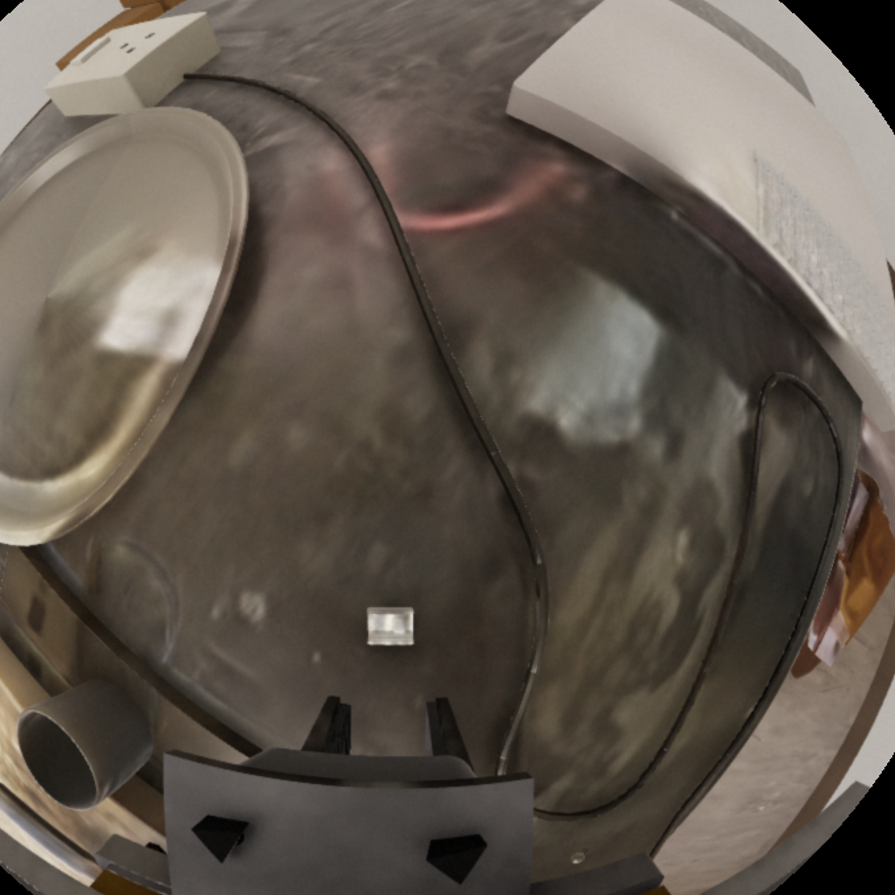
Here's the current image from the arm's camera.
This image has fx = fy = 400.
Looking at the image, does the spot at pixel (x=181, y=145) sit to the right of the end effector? no
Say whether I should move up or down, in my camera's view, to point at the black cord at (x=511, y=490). up
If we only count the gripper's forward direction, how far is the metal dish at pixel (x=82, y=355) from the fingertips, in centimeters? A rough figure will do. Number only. 2
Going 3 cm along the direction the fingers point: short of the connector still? no
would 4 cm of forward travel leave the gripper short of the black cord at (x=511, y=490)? no
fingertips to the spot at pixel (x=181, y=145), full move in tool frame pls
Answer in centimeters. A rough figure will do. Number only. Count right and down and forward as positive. [-12, -26, +2]
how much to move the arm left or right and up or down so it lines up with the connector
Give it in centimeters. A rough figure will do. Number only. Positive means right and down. [+0, -3]
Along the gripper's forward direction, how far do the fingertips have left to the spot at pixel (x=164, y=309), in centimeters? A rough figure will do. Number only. 2
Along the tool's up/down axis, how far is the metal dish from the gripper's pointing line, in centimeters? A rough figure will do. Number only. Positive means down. -13
